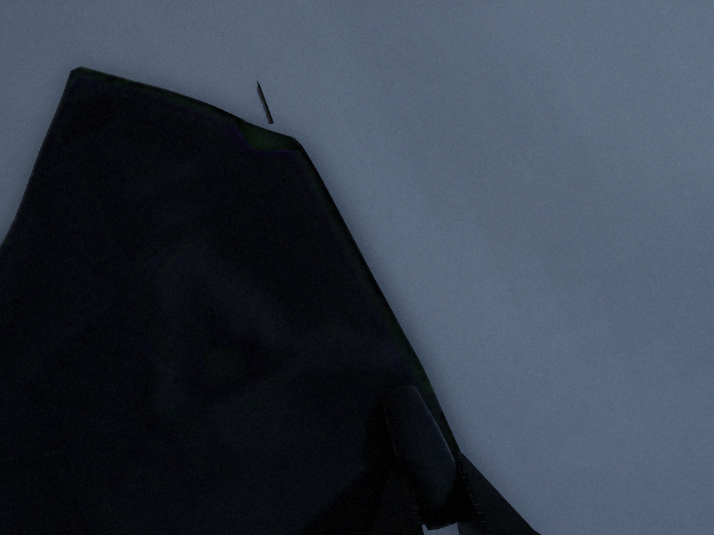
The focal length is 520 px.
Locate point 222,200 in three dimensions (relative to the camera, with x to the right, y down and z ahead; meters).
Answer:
(-0.036, -0.018, 0.138)

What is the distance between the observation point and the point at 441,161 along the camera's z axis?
0.478 ft

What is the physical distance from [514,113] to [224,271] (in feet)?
0.292

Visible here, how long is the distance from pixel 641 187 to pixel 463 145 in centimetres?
4.7

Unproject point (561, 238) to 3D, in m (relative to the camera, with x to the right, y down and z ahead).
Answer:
(0.053, -0.008, 0.135)

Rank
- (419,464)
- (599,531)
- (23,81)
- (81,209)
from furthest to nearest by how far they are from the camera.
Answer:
(23,81)
(81,209)
(599,531)
(419,464)

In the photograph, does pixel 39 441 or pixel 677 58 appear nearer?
pixel 39 441

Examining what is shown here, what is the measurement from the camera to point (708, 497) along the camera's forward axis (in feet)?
0.392

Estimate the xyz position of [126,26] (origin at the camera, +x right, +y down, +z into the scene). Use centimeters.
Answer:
(-7.5, -7.8, 16.8)

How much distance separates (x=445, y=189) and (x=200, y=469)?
9.3 centimetres

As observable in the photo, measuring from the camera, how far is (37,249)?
0.433 ft

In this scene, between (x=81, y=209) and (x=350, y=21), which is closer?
(x=81, y=209)

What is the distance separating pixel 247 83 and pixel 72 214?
0.210 ft

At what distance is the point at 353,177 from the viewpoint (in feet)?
0.487

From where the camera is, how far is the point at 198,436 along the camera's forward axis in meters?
0.116

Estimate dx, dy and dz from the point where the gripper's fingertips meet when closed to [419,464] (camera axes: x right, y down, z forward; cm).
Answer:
(-0.3, -0.3, -1.3)

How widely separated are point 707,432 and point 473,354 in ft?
0.189

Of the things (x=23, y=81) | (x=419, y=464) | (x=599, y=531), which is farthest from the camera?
(x=23, y=81)

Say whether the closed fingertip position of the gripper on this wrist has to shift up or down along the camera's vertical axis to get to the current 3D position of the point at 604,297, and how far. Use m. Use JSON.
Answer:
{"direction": "up", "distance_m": 0.032}

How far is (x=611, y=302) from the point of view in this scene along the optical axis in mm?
132

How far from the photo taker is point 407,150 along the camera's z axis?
149 millimetres

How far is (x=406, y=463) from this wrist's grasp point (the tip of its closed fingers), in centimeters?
1.3

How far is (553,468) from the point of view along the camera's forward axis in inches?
4.79

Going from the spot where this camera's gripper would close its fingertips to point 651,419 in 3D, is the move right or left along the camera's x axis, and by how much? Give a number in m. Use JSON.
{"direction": "right", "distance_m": 0.057}

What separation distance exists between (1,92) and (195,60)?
6.0cm

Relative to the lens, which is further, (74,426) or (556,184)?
(556,184)

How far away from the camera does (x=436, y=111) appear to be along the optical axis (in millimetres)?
149
